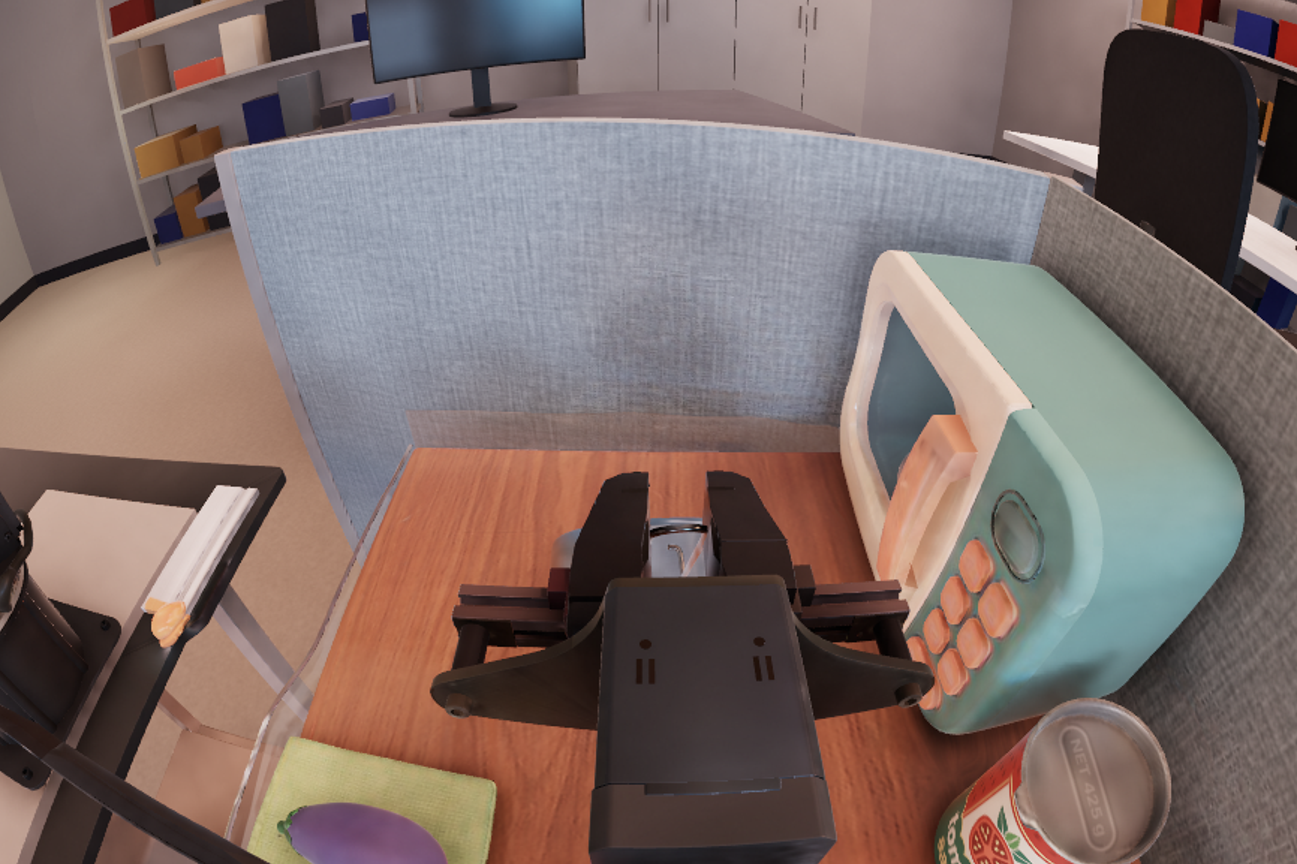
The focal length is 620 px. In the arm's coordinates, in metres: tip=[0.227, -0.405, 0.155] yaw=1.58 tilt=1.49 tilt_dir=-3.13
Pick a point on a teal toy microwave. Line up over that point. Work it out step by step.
Teal toy microwave: at (981, 478)
Spot straight below the gripper: (665, 725)
Error right in the picture ≈ 0.118 m
Error up in the picture ≈ 0.034 m
Picture right, in the arm's axes = (cos(yaw), sin(yaw)) = (cos(1.58), sin(1.58)) = (-0.009, 1.000)
Picture up, in the arm's axes = (-sin(yaw), cos(yaw)) = (-1.000, -0.009)
Move = error right × picture right + error up × picture up = 0.118 × (-0.009, 1.000) + 0.034 × (-1.000, -0.009) = (-0.035, 0.118) m
Goal = tip + move = (0.227, -0.405) + (-0.035, 0.118) = (0.192, -0.287) m
Length of the move = √((-0.035)² + 0.118²) = 0.123 m
Lined up before the move (within 0.02 m)? 0.123 ≥ 0.02, so no
